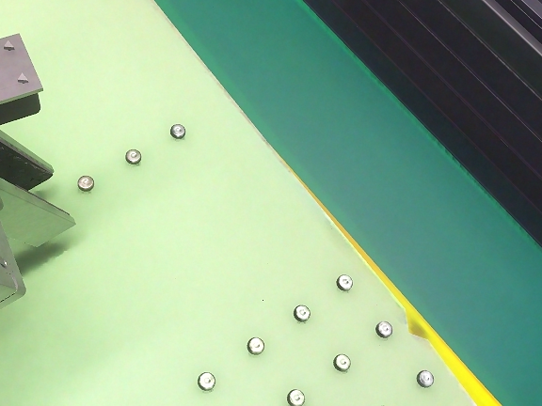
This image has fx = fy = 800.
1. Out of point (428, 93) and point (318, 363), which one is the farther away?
Out of point (428, 93) and point (318, 363), the one further from the camera is point (428, 93).
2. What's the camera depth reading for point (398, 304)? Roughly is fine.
The z-distance from the camera to point (398, 304) is 43 centimeters.
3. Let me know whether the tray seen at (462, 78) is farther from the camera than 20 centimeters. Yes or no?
yes
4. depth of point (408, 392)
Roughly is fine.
From the lens, point (408, 392) is about 41 centimeters away.
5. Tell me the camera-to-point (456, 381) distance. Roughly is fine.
In camera coordinates, point (456, 381) has a depth of 42 centimeters.
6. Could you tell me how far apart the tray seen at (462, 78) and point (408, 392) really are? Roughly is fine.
The segment joining the tray seen at (462, 78) and point (408, 392) has a length of 17 centimeters.
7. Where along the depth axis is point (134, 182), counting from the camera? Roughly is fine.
In this image, the depth of point (134, 182) is roughly 43 centimeters.
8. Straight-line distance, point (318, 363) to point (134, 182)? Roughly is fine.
The actual distance between point (318, 363) and point (134, 182) is close to 14 centimeters.
